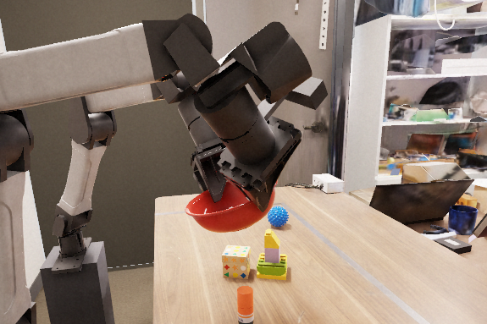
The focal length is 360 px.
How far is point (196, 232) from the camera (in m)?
1.105
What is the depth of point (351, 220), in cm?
113.9
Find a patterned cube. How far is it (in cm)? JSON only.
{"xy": [235, 266], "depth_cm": 81.6}
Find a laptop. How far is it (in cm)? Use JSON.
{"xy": [423, 202], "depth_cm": 131.7}
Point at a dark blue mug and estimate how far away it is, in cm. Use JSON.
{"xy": [459, 224], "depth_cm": 126.4}
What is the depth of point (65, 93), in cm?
38.4
